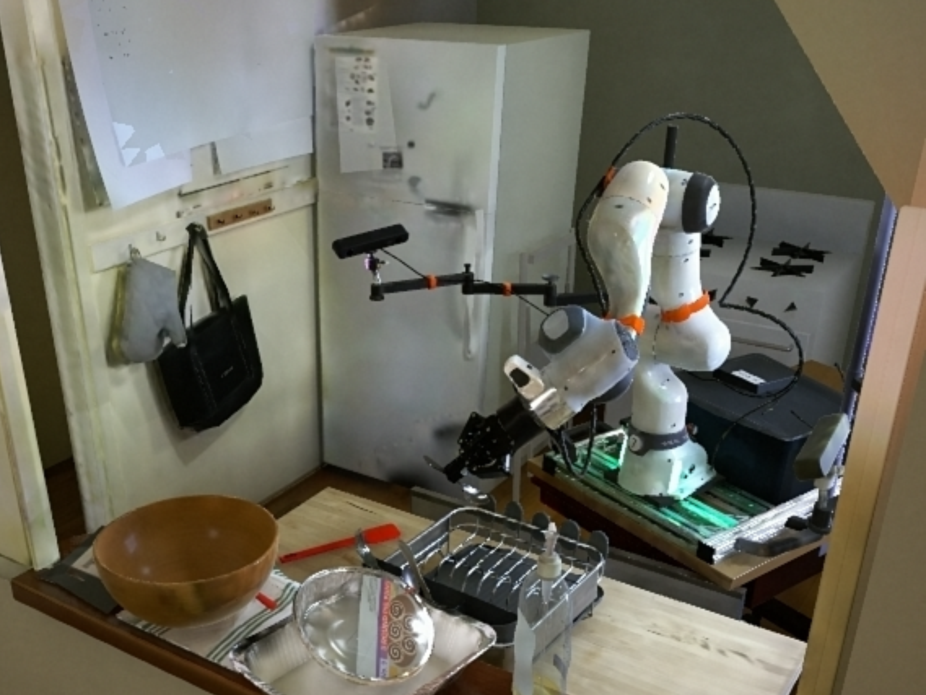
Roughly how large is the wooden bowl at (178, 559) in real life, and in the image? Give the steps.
Physical size: about 26.1 cm
Edge pixels: (94, 561), (274, 561)
Size in pixels = 274 - 94 = 180 px
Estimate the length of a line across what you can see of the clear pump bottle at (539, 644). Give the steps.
Physical size: about 7.9 cm
Edge pixels: (514, 644), (570, 646)
Size in pixels = sqrt((570 - 514)^2 + (646 - 644)^2) = 56 px
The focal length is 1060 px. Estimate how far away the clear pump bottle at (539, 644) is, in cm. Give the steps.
Distance from the camera = focal length * physical size / size in pixels = 1060 * 7.9 / 56 = 149.5 cm
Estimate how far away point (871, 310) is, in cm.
199.4
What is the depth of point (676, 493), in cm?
222.0
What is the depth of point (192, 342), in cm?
347.8
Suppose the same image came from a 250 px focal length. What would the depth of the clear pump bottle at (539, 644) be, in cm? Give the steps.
Distance from the camera = focal length * physical size / size in pixels = 250 * 7.9 / 56 = 35.3 cm
